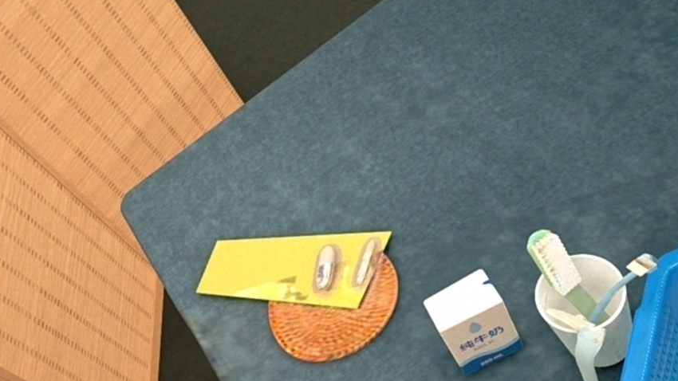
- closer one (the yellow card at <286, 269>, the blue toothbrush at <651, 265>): blue toothbrush
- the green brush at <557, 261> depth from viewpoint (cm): 80
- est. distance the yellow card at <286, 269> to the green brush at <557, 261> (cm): 36
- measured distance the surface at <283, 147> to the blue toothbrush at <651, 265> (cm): 58
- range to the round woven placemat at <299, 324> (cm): 101
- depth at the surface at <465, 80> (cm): 114
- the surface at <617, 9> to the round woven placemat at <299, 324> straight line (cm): 56
